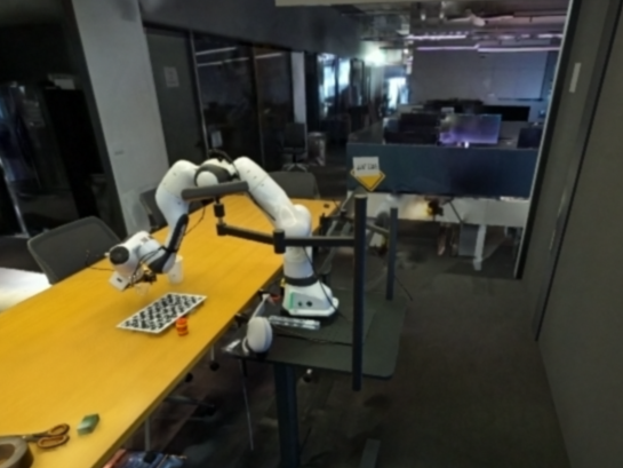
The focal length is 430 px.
Does the gap between the lens and pixel (272, 435) exceed 17 ft? -> No.
Does the gap between the lens and pixel (177, 438) exceed 4 ft? -> Yes.
Does the gap between the lens and pixel (202, 237) exceed 7 ft? -> Yes.
Does the gap between the lens and pixel (354, 398) exceed 4.9 ft? -> Yes.
Does the gap between the lens and pixel (254, 429) exceed 4.3 ft? -> Yes.
